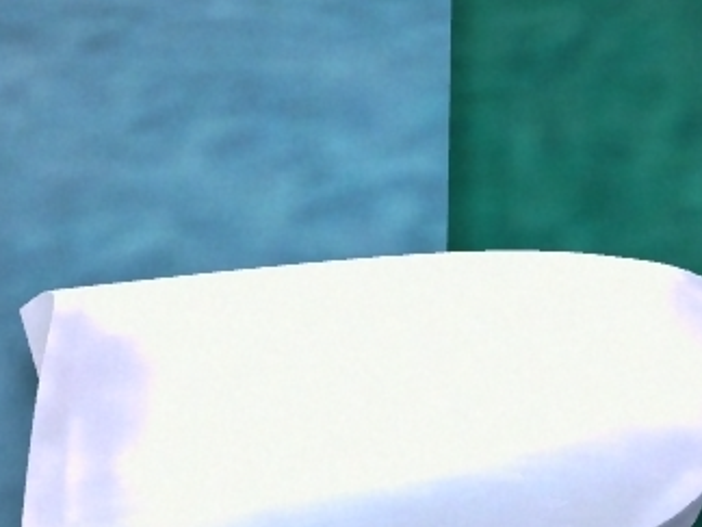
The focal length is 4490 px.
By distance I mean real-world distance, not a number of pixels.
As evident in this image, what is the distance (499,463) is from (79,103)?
0.120m

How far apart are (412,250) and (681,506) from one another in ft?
0.247

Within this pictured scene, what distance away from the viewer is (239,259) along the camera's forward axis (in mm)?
588

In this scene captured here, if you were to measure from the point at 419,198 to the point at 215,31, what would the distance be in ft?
0.170

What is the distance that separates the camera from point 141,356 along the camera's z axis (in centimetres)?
53.8

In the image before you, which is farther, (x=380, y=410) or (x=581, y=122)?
(x=581, y=122)

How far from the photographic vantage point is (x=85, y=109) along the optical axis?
2.029ft

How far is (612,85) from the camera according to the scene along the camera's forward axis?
0.608 m

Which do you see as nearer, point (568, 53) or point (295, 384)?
point (295, 384)

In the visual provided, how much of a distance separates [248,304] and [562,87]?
81 mm

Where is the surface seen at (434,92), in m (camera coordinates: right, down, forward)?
(0.011, -0.023, 0.612)

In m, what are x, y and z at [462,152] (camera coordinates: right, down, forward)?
(0.015, -0.015, 0.600)

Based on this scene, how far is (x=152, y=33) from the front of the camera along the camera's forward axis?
2.071ft

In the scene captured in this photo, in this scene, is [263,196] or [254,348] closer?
[254,348]

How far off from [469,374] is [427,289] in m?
0.017

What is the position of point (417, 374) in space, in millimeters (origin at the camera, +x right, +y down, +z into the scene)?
(8, 13, 530)

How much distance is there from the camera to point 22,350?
578mm

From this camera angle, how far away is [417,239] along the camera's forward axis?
58.6 cm

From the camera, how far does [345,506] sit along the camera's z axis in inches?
20.60

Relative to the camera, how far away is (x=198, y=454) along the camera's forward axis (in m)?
0.526
